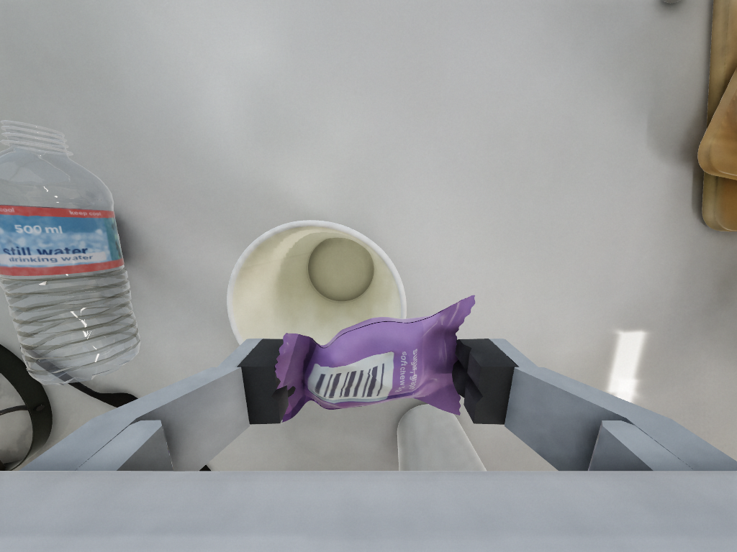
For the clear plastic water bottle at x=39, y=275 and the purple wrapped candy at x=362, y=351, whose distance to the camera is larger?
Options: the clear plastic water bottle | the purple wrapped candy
the clear plastic water bottle
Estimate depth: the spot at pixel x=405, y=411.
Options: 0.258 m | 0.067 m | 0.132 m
0.258 m
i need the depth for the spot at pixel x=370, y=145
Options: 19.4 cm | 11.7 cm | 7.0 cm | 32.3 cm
19.4 cm
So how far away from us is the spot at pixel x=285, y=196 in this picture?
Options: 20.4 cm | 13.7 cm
20.4 cm
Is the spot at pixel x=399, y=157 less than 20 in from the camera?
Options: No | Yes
Yes
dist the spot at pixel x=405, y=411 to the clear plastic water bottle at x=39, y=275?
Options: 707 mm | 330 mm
330 mm
